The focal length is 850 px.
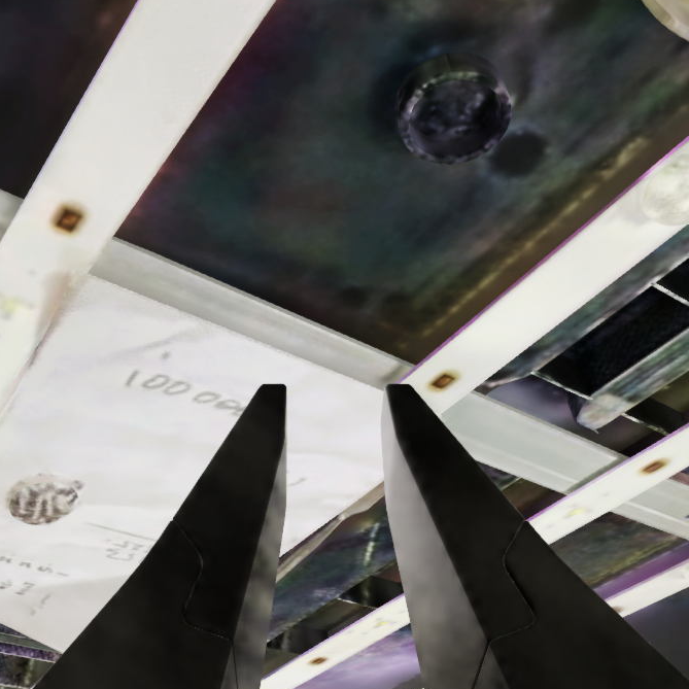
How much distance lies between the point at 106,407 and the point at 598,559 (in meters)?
0.180

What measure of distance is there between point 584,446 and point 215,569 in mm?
156

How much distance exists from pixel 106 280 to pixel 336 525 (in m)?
0.113

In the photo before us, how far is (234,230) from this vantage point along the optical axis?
0.534ft

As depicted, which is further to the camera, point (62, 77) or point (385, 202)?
point (385, 202)

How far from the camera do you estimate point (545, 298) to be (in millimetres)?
177

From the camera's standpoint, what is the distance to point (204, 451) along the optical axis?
0.207 m

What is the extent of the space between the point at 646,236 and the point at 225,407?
0.318 ft

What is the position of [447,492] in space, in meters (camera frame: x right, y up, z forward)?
(0.013, -0.018, 0.106)

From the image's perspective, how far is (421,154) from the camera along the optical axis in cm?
14.6

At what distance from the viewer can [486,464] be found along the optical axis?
0.238 metres

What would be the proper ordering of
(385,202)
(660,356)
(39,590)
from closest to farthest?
(385,202) < (660,356) < (39,590)

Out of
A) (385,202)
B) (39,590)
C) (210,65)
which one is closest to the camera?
(210,65)

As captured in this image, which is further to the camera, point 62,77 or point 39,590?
point 39,590

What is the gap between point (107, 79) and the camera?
0.130 m

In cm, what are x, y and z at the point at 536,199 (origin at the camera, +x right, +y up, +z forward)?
(3.7, 2.8, 16.5)

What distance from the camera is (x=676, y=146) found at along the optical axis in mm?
151

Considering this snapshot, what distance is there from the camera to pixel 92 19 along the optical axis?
12.6 centimetres

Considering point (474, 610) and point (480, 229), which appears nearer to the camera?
point (474, 610)

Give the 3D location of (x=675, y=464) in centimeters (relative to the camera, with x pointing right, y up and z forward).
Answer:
(8.8, -3.2, 23.4)

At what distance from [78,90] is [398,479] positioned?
81 millimetres

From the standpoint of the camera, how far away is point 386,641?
33.0 centimetres
